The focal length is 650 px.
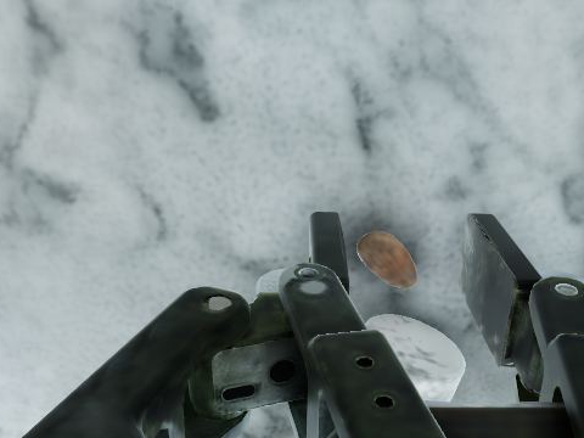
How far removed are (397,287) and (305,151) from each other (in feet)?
0.158

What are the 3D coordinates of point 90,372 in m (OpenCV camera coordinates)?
(-0.060, 0.046, 0.194)

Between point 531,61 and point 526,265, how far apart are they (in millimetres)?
54

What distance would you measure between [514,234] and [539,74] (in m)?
0.043

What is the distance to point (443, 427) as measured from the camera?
0.092 m

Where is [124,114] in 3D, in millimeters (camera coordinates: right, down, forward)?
(-42, -26, 163)

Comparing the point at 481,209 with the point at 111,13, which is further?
the point at 481,209

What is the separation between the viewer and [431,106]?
0.536 feet

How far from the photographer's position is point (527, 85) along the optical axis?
6.37 inches

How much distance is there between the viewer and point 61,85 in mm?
160

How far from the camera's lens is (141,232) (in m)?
0.176

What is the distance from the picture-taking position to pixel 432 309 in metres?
0.188

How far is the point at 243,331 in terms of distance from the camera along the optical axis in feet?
0.378

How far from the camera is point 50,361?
0.193m

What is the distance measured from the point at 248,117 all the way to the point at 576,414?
0.104 metres

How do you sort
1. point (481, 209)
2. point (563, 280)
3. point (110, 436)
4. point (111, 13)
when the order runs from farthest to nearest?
1. point (481, 209)
2. point (111, 13)
3. point (563, 280)
4. point (110, 436)

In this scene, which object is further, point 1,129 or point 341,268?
point 1,129
